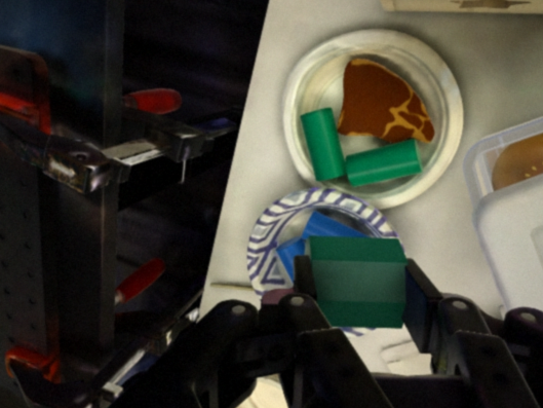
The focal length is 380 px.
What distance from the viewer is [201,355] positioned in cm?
9.6

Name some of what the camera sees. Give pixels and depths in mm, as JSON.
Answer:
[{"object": "toy steak", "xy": [396, 120], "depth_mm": 314}, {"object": "dark green block", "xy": [361, 279], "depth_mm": 153}, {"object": "clear plastic storage box", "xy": [476, 183], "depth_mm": 218}, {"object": "green cylinder", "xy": [374, 172], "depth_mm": 320}]

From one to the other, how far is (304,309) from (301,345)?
20 mm

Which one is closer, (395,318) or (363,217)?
(395,318)

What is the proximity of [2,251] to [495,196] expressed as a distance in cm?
35.1

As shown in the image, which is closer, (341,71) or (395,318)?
(395,318)

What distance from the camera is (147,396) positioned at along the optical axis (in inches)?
3.26

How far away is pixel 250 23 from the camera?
1.074 meters

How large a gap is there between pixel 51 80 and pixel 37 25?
0.034 meters

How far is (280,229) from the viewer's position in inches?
15.18

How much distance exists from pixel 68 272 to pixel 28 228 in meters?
0.046

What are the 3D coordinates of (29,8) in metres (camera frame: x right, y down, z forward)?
(-0.152, -0.123, 0.241)

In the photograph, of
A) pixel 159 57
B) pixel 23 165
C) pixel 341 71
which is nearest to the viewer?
pixel 23 165

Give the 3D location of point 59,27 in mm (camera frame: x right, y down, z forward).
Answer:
(-132, -110, 238)

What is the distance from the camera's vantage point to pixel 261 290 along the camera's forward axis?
1.249 ft

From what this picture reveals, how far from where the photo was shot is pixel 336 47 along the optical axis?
310mm

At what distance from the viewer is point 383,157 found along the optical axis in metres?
0.314

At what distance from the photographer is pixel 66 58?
244 millimetres
